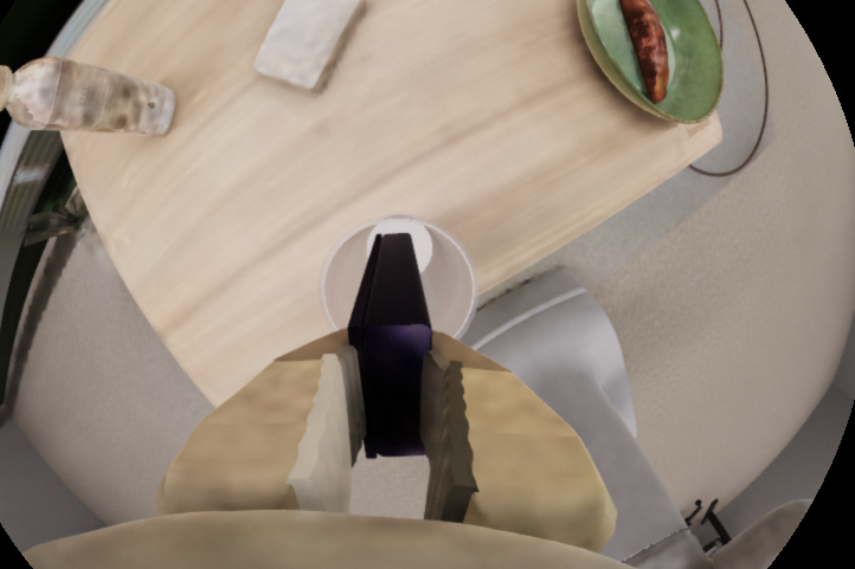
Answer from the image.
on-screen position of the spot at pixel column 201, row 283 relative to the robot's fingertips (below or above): Above.
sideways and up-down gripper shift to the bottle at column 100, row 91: Left by 24 cm, up by 16 cm.
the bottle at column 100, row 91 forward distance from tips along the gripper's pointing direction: 7 cm.
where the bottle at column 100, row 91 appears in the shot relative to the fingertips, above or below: Above.
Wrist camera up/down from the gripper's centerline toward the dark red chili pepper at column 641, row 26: Up.
